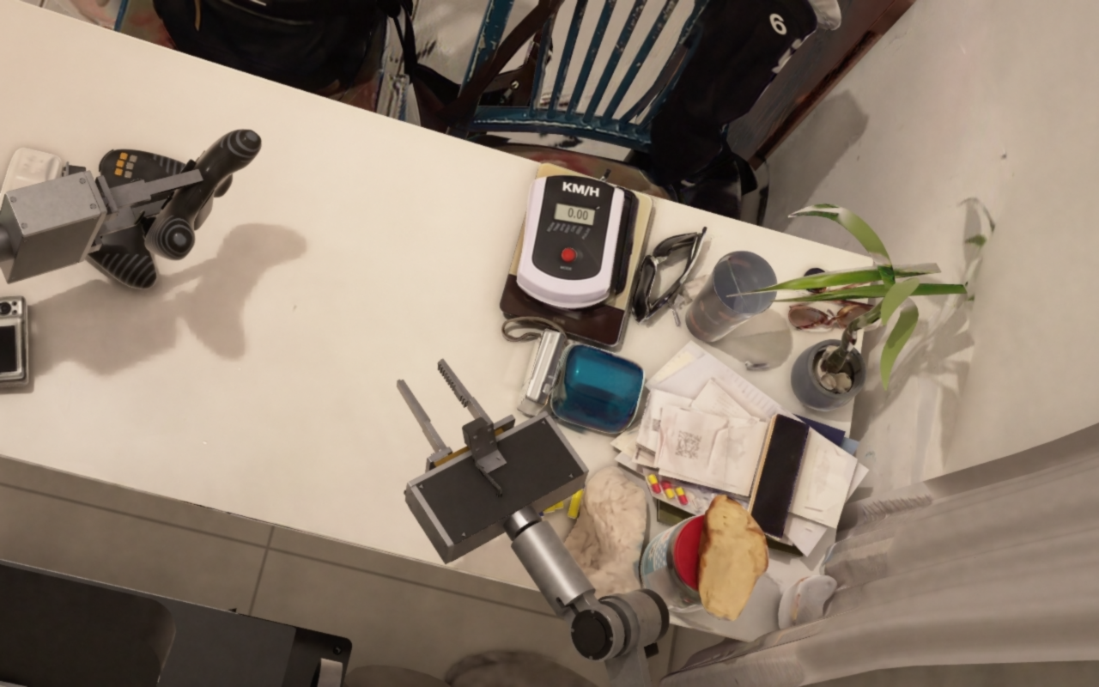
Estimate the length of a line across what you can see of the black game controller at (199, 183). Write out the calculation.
True size ≈ 14.8 cm
Edges: (151, 251), (238, 129)
Apparent size = √((238 − 151)² + (251 − 129)²) = 150 px
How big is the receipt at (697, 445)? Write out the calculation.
True size ≈ 8.1 cm
Edges: (658, 437), (726, 452)
Apparent size = √((726 − 658)² + (452 − 437)²) = 70 px
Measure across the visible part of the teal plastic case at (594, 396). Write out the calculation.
True size ≈ 9.2 cm
Edges: (586, 427), (608, 351)
Apparent size = √((608 − 586)² + (427 − 351)²) = 79 px
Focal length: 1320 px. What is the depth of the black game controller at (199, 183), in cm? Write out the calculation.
Distance = focal length × true size ÷ apparent size = 1320 × 14.8 ÷ 150 = 130.2 cm
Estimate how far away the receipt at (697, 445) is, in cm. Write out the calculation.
Distance = focal length × true size ÷ apparent size = 1320 × 8.1 ÷ 70 = 152.7 cm
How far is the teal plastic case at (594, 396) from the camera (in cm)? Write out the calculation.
Distance = focal length × true size ÷ apparent size = 1320 × 9.2 ÷ 79 = 153.7 cm
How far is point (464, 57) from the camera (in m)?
2.518
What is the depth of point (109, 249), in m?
1.425
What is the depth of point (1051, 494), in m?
1.114
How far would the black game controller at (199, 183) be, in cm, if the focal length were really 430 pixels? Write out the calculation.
Distance = focal length × true size ÷ apparent size = 430 × 14.8 ÷ 150 = 42.4 cm
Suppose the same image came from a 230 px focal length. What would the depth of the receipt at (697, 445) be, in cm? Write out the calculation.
Distance = focal length × true size ÷ apparent size = 230 × 8.1 ÷ 70 = 26.6 cm
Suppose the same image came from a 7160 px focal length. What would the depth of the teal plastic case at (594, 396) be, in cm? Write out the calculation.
Distance = focal length × true size ÷ apparent size = 7160 × 9.2 ÷ 79 = 833.8 cm
